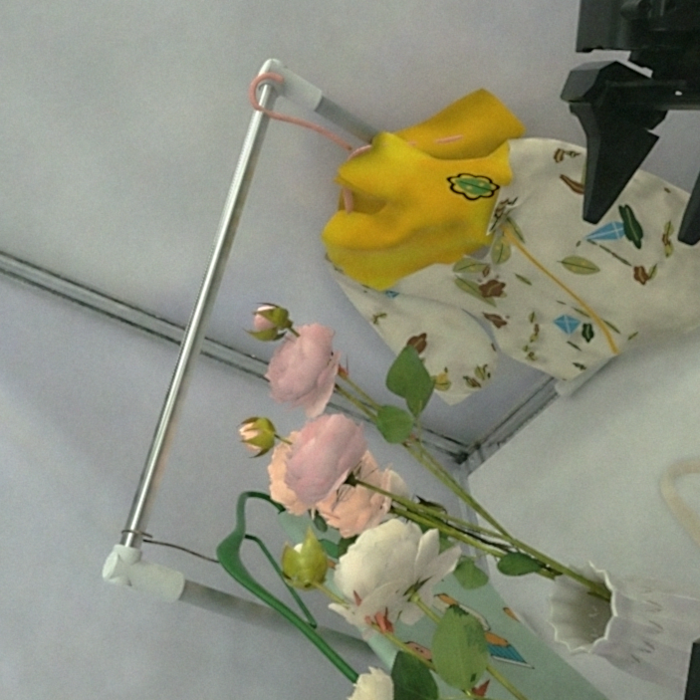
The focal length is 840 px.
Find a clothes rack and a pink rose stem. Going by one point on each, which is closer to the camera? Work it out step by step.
Clothes rack: pixel (230, 215), depth ≈ 73.5 cm
Pink rose stem: pixel (332, 447), depth ≈ 57.8 cm
Depths: 57.8 < 73.5
Answer: pink rose stem
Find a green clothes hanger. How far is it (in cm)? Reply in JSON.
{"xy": [234, 563], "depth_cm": 67.9}
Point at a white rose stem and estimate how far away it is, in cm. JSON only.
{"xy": [379, 568], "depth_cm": 45.9}
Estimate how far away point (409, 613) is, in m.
0.484
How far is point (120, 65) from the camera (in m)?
0.870
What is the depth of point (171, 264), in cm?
104.4
